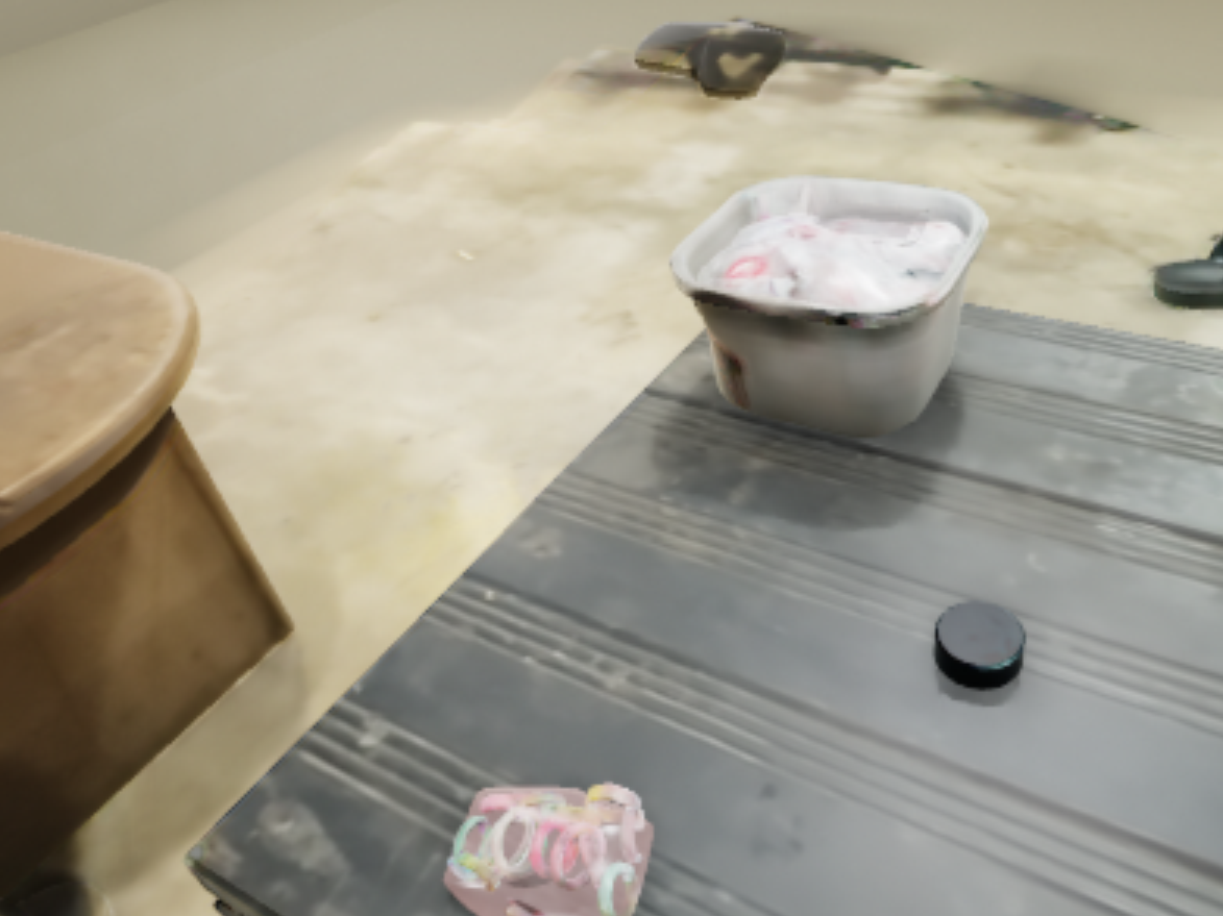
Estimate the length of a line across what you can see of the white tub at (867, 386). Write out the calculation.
Actual span ≈ 15.7 cm
Opposite edges: (669, 259), (956, 326)
Apparent span = √((956 - 669)² + (326 - 259)²) = 295 px
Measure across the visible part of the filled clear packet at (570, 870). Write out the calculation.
Actual span ≈ 7.3 cm
Opposite edges: (444, 874), (647, 868)
Apparent span = √((647 - 444)² + (874 - 868)²) = 203 px
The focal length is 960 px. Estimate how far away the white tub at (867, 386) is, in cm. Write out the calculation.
Depth = focal length × actual span / apparent span = 960 × 15.7 / 295 = 51.1 cm
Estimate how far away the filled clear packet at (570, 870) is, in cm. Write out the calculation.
Depth = focal length × actual span / apparent span = 960 × 7.3 / 203 = 34.5 cm
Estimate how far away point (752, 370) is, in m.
0.508
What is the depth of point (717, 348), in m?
0.514
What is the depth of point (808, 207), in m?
0.577
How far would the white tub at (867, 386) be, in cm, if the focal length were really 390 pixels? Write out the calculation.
Depth = focal length × actual span / apparent span = 390 × 15.7 / 295 = 20.8 cm
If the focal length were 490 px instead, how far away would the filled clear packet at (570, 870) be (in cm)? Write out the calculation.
Depth = focal length × actual span / apparent span = 490 × 7.3 / 203 = 17.6 cm
